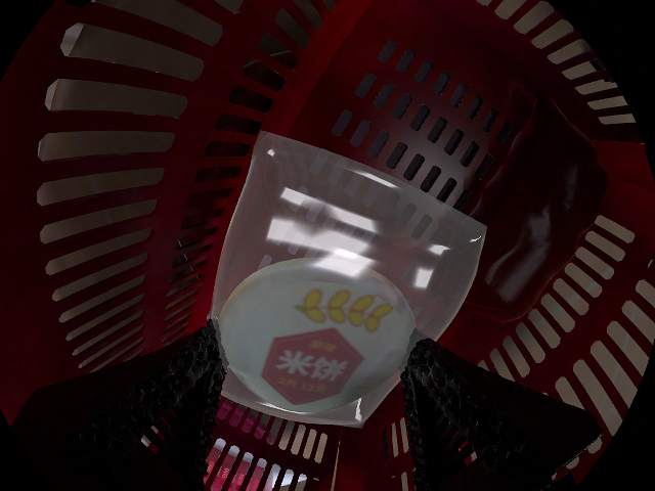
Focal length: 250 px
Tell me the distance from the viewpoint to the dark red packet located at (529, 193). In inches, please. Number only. 3.3
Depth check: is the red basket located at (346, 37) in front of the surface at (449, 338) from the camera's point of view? Yes
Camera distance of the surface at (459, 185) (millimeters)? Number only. 124
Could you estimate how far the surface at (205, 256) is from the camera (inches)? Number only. 5.2
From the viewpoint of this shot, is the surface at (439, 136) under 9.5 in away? Yes
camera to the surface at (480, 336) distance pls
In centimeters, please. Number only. 14.3
